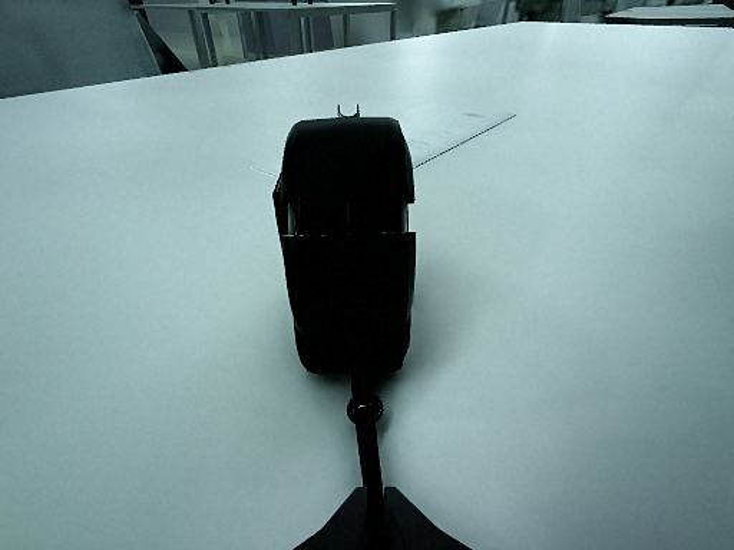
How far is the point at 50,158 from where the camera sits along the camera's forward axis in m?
0.355

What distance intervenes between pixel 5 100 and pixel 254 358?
26.33 inches

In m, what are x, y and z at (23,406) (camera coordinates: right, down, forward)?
(-0.124, 0.047, 0.141)

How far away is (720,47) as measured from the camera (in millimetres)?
931

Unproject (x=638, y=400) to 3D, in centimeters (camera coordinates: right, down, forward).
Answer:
(9.7, 4.5, 14.0)

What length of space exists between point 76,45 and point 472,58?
784mm

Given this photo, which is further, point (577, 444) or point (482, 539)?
point (577, 444)

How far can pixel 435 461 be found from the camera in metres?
0.123

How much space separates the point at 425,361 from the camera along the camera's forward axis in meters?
0.156

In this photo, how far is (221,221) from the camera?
0.253 metres

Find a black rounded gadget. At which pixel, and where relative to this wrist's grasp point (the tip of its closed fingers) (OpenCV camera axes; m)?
(372, 179), offset (-0.001, -0.088, 0.012)

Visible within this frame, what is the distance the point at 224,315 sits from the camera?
17.9 centimetres

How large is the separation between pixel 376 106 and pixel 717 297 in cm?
41.5

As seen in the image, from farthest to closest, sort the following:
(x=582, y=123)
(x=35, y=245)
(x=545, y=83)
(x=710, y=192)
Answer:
1. (x=545, y=83)
2. (x=582, y=123)
3. (x=710, y=192)
4. (x=35, y=245)

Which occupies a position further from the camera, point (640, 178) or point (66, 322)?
point (640, 178)

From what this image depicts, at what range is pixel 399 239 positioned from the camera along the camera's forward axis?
0.112m

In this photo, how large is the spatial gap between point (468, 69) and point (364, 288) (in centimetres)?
74.1

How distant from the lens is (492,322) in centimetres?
17.3
